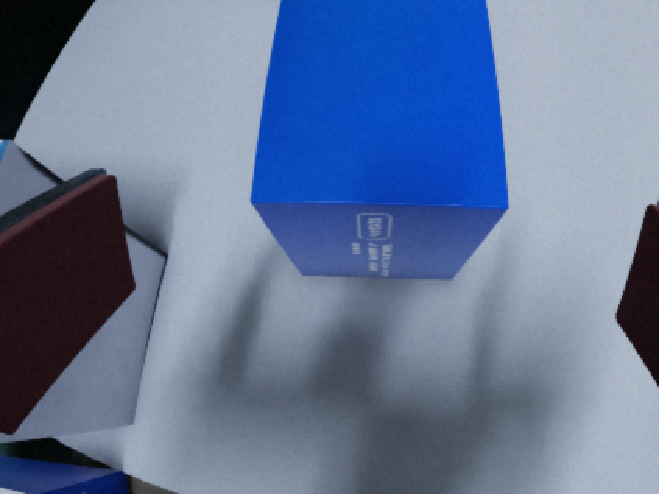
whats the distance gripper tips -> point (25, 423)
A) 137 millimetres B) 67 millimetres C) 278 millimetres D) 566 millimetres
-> A
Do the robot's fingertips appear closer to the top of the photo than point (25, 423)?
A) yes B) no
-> A
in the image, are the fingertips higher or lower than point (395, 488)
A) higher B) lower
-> A
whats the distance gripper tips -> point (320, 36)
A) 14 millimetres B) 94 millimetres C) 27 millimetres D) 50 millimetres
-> B
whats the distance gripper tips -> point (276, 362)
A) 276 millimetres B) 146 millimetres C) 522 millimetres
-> B
